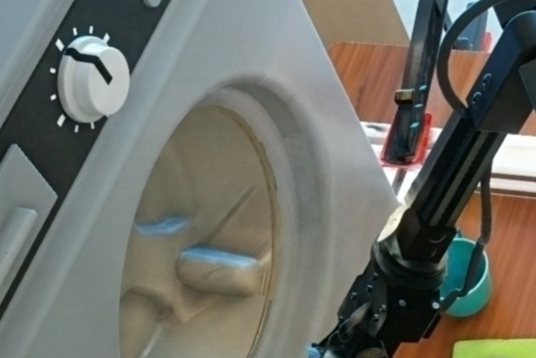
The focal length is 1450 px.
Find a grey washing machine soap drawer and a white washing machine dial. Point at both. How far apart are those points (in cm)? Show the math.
Grey washing machine soap drawer: pixel (16, 197), depth ≈ 79.3 cm
White washing machine dial: pixel (88, 93), depth ≈ 81.8 cm
Difference in the image plane ≈ 6.8 cm
Depth difference = 81.8 - 79.3 = 2.5 cm
Distance = √(difference in the image plane² + depth difference²) = √(6.8² + 2.5²) = 7.2 cm
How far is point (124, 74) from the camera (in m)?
0.845
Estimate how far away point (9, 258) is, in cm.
77.3
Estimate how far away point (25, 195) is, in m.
0.800
